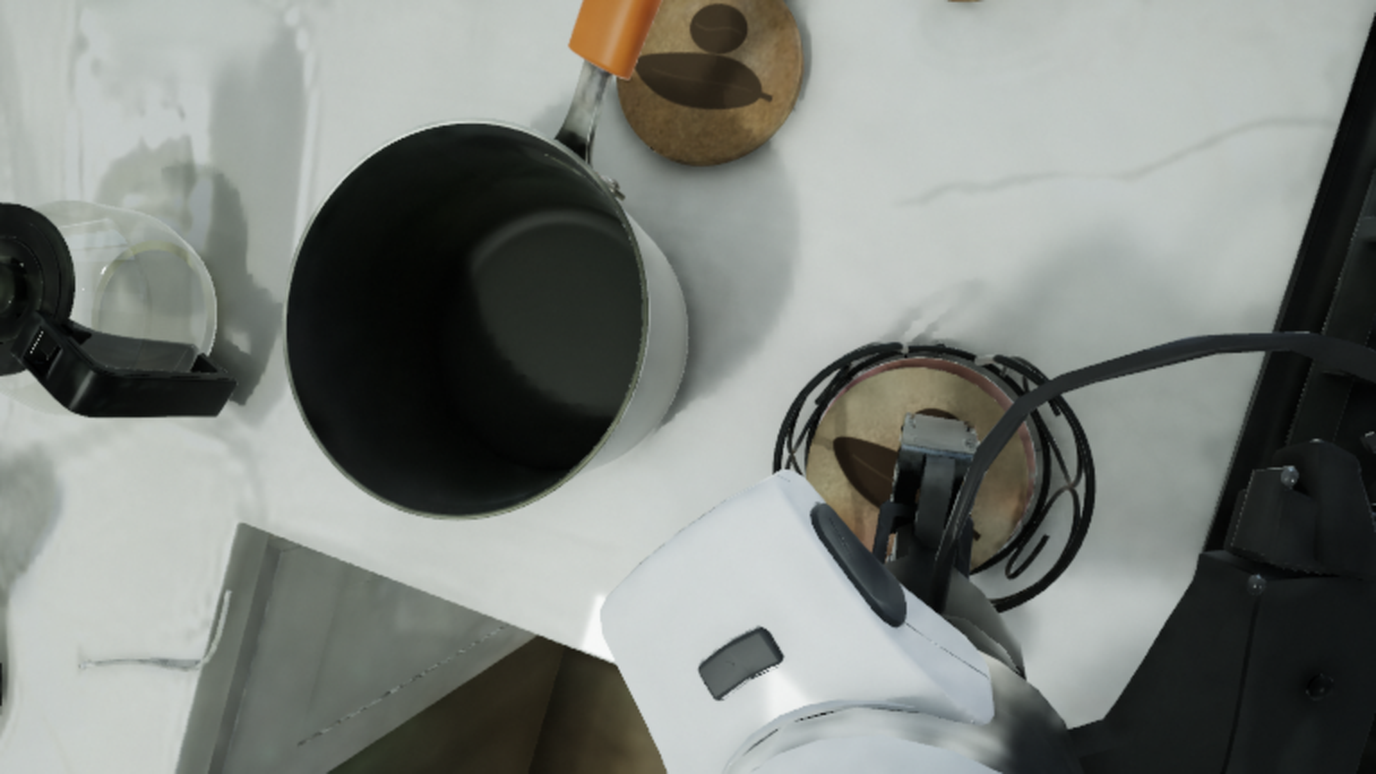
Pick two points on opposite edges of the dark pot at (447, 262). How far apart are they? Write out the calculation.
True size ≈ 16.8 cm
Edge pixels: (286, 279), (659, 249)
Apparent size = √((659 - 286)² + (279 - 249)²) = 374 px
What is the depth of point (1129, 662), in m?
0.38
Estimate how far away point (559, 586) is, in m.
0.45
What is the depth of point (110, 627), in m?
0.53
